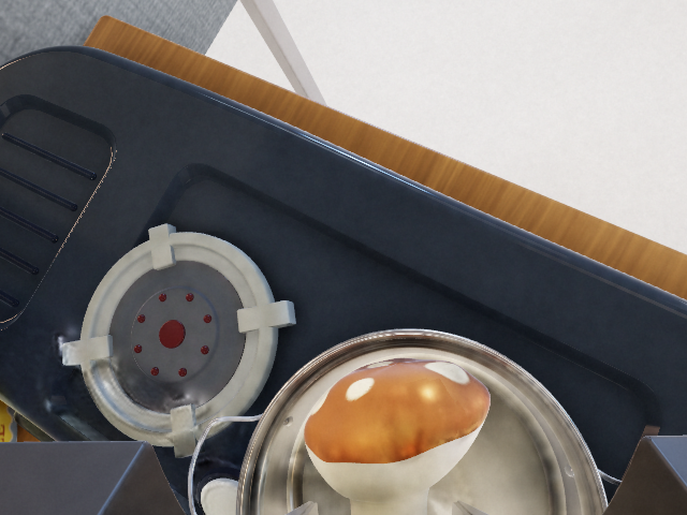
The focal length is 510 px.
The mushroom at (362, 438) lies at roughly 0.119 metres from the camera.
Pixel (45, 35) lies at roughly 0.292 metres from the camera.
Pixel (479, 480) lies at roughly 0.158 metres from the camera.
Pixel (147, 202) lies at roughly 0.215 metres from the camera.
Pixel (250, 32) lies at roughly 1.117 metres from the camera.
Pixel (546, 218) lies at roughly 0.220 metres from the camera.
